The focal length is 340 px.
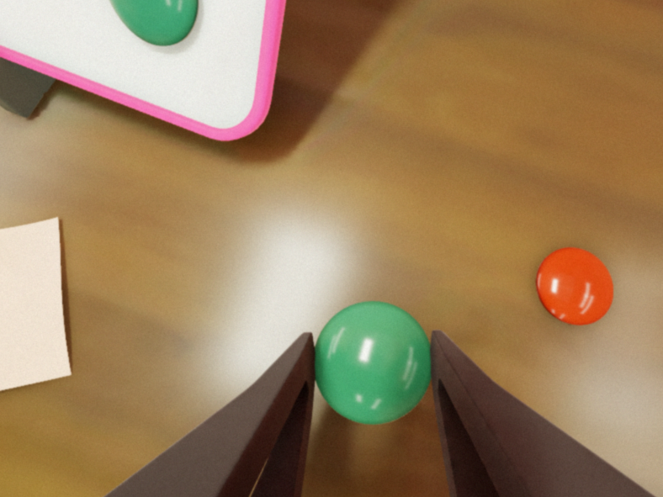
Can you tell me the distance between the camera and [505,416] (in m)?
0.058

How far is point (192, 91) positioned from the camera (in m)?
0.163

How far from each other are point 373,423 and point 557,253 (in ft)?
0.418

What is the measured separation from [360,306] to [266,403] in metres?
0.051

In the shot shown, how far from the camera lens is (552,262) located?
6.31 inches

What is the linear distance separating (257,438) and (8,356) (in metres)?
0.163

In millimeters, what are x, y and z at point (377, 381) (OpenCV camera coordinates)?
(15, 41, 103)

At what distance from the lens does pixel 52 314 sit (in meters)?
0.169

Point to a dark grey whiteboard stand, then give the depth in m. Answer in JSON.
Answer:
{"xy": [3, 76], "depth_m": 0.182}

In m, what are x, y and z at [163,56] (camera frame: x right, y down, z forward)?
(-0.069, -0.080, 0.160)

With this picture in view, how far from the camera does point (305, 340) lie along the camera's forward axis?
101 millimetres

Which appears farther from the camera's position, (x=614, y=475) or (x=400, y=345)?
(x=400, y=345)

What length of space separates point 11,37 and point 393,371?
0.726ft

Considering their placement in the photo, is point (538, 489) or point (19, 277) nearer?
point (538, 489)

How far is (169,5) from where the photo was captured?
0.142 meters

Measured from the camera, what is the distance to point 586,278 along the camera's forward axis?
0.503ft

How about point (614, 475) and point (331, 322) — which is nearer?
point (614, 475)

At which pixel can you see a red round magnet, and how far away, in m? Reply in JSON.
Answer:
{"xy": [581, 279], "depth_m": 0.153}

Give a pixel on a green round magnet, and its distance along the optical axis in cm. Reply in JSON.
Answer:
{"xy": [395, 364], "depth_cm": 10.4}

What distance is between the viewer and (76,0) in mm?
160
